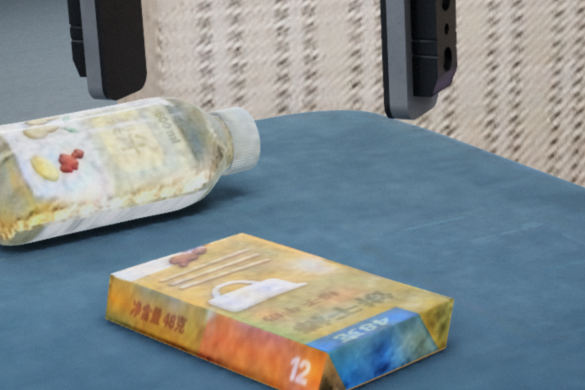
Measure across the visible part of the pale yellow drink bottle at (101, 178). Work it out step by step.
Physical span: about 6.8 cm
Endpoints: (89, 109), (110, 224)
Span in pixels = sqrt((110 - 89)^2 + (224 - 109)^2) = 117 px
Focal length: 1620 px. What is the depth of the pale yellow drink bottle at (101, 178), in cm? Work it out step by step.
Distance from the camera = focal length * physical span / span in pixels = 1620 * 6.8 / 117 = 94.2 cm
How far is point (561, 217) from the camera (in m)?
0.925
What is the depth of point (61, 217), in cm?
91.8
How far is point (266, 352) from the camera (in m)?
0.720
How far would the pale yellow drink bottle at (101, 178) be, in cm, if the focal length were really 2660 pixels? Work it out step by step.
Distance from the camera = focal length * physical span / span in pixels = 2660 * 6.8 / 117 = 154.6 cm
